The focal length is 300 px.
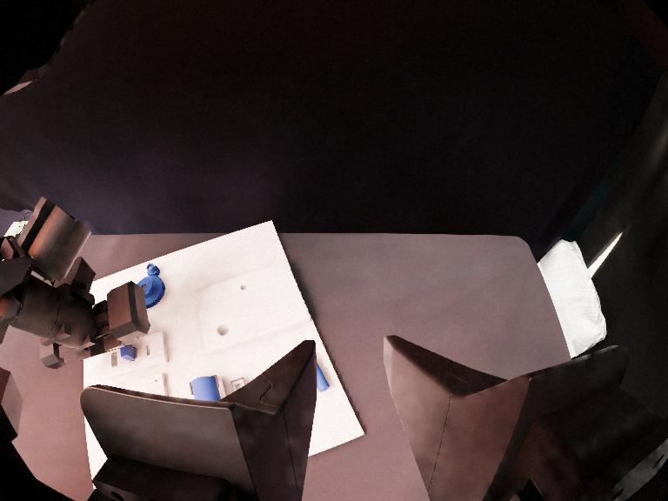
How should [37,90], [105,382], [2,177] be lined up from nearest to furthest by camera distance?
[105,382] → [37,90] → [2,177]

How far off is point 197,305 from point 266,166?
60.1cm

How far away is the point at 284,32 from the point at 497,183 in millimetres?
837

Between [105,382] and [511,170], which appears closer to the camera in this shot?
[105,382]

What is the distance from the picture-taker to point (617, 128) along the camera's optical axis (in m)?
0.605

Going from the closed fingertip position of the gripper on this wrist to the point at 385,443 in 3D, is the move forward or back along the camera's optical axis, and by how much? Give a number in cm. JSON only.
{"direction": "forward", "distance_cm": 19.2}

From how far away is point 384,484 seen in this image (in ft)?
0.867

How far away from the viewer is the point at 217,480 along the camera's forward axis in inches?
1.30

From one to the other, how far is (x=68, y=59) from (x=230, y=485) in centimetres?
99.8

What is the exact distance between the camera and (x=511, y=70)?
1.829 feet

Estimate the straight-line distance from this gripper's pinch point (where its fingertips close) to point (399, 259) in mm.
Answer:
386

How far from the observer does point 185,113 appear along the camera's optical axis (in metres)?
0.706

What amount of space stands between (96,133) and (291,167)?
68.8 cm

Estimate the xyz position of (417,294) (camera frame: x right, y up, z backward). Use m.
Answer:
(0.124, -0.066, -0.433)

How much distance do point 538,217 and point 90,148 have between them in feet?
5.739

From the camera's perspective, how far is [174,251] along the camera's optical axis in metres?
0.497

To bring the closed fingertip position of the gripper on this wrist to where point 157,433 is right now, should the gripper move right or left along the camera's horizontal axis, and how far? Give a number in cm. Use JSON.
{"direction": "left", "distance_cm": 3.1}

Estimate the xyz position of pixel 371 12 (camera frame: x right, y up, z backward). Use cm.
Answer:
(7.8, 49.0, -48.0)

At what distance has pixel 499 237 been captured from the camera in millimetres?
506

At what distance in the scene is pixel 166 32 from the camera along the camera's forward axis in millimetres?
481

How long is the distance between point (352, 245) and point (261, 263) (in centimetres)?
15.3

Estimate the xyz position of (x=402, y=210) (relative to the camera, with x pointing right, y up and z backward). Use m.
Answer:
(0.248, 0.144, -1.064)

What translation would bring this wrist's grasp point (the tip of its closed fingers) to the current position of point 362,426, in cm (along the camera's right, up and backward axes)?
(2.8, -17.1, -20.7)

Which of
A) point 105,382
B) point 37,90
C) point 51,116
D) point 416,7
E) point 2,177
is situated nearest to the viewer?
point 105,382

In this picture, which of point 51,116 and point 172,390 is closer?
point 172,390

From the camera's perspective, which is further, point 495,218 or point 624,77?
point 495,218

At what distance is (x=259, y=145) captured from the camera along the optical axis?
32.81 inches
